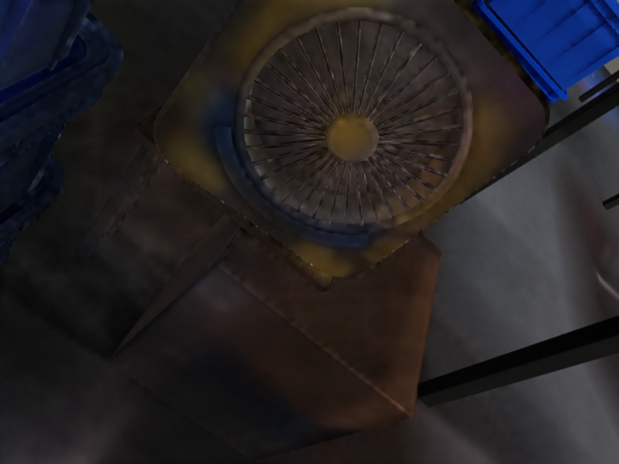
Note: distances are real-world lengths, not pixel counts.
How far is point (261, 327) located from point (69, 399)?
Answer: 12.3 inches
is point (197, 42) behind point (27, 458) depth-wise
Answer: yep
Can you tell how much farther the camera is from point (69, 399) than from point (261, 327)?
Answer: 4.8 inches
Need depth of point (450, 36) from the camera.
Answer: 13.5 inches
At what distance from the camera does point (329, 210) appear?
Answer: 18.6 inches
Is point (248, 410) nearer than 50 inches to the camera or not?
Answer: yep
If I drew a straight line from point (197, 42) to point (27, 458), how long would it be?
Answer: 36.4 inches
